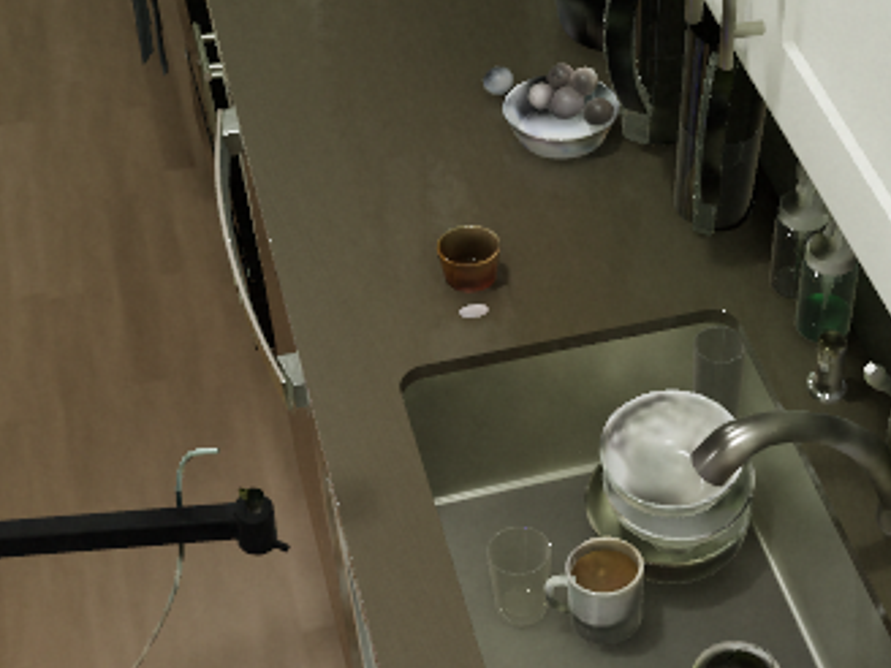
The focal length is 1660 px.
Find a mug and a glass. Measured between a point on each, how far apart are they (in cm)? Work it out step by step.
Mug: pixel (612, 612), depth ~ 178.9 cm
Glass: pixel (517, 549), depth ~ 183.4 cm
Offset in the image plane ~ 12.7 cm
Depth offset = 183.4 - 178.9 = 4.5 cm
Straight-line distance = sqrt(offset in the image plane**2 + depth offset**2) = sqrt(12.7**2 + 4.5**2) = 13.5 cm
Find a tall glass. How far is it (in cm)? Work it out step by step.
Location: (713, 370)
Edge pixels: (692, 372), (744, 372)
Apparent span = 744 - 692 = 52 px
True span ~ 5.8 cm
Depth = focal length * true span / apparent span = 1660 * 5.8 / 52 = 185.2 cm
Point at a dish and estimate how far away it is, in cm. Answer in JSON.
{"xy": [550, 128], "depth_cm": 206.7}
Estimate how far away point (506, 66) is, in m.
2.15
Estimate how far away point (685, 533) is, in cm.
187.5
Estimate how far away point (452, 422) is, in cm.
188.3
